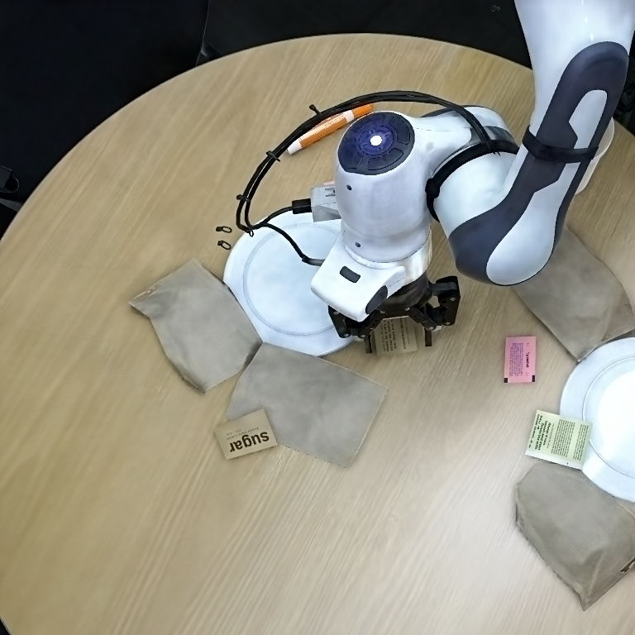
Camera distance of the tan packet seen at (257, 427)? Round it. Tell me briefly. It's 1.4 metres away.
Guess how far the pale green packet seen at (556, 429) is from the lens. Round it. Tell me briefly. I'd say 1.4 metres.
Next, the distance between the pale green packet seen at (556, 429) and the tan packet seen at (257, 427). Round it. Tell me briefly. About 0.3 metres apart.
